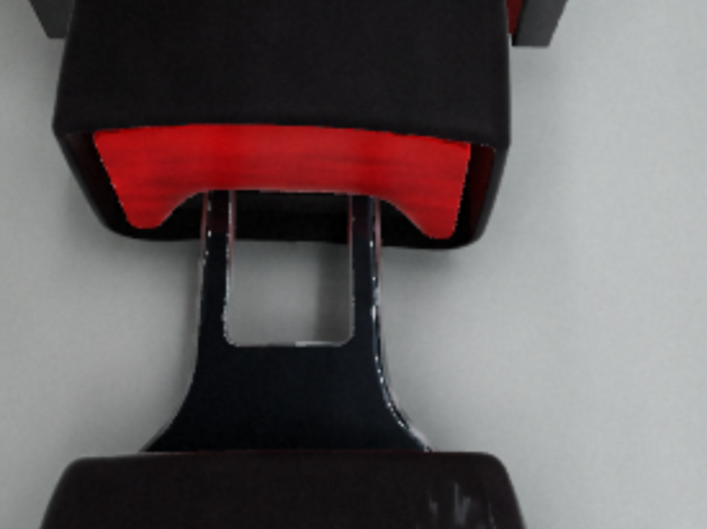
- How far does the spot at pixel <42, 440> lie from the point of view of this shot? No need to be exact. Tell me briefly.
- 10 cm or so.
- how about the spot at pixel <263, 24>, is it farther than 10 cm from the camera
(yes/no)
- No
- Quick one: depth of the spot at pixel <168, 237>? No need to be exact. Tell me briefly.
- I'd estimate 11 cm.
- Quick one: depth of the spot at pixel <39, 111>? No need to be exact. Tell me briefly.
- Estimated at 12 cm.
- What depth would a depth sensor at the camera report for the spot at pixel <533, 132>? No need to be exact. Tell me briefly.
- The depth is 12 cm.
- I want to know how far the spot at pixel <62, 322> is from the camera. No need to be exact. Tell me briefly.
- Around 11 cm.
